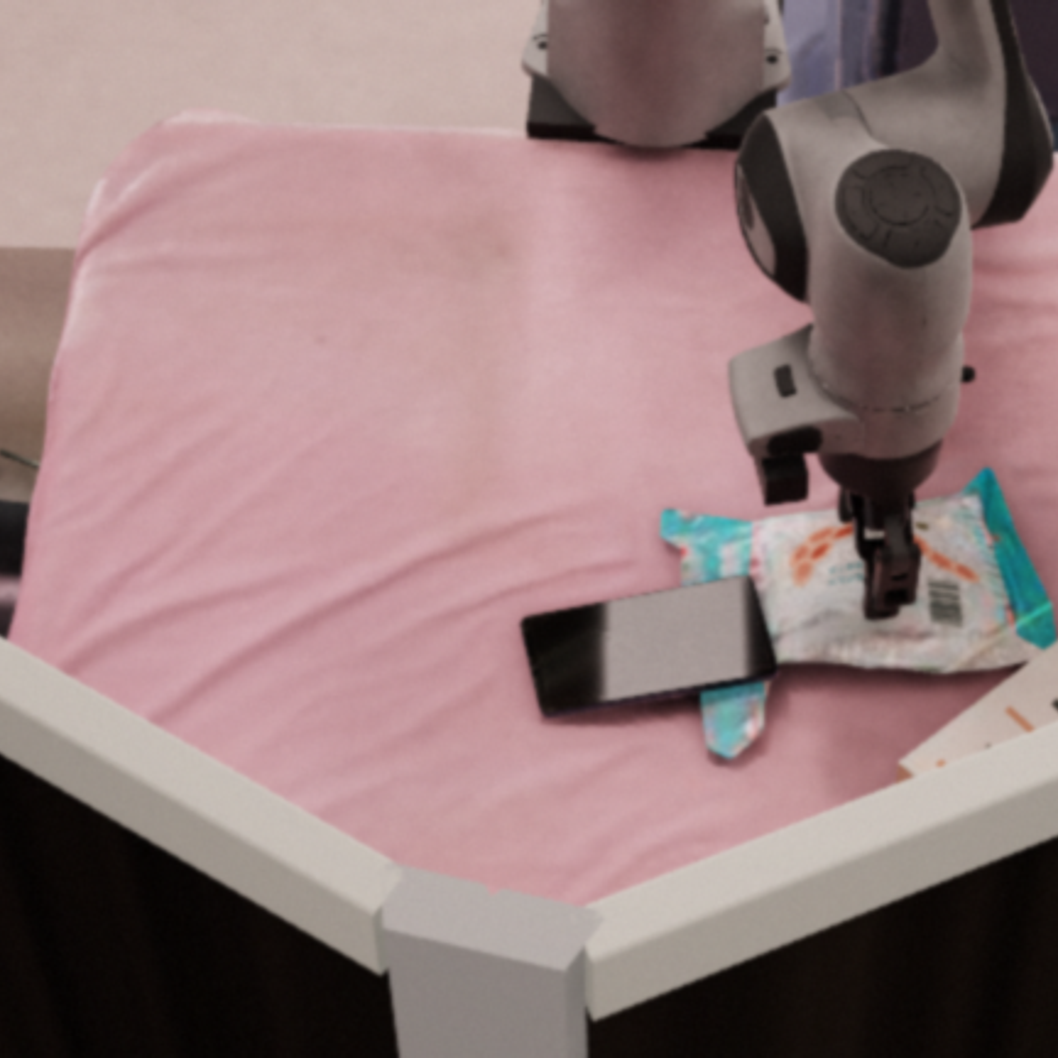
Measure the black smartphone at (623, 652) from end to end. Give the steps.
Actual span ≈ 14.7 cm
Edge pixels: (530, 670), (766, 625)
Span in the image = √((766 - 530)² + (670 - 625)²) = 240 px
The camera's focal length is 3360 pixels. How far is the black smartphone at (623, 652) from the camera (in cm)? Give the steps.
Distance = focal length · actual span / span in the image = 3360 · 14.7 / 240 = 205.8 cm
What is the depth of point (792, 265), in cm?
186.3
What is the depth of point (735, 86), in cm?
229.9
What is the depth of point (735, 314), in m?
2.23
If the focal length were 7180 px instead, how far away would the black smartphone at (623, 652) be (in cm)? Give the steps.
Distance = focal length · actual span / span in the image = 7180 · 14.7 / 240 = 439.8 cm
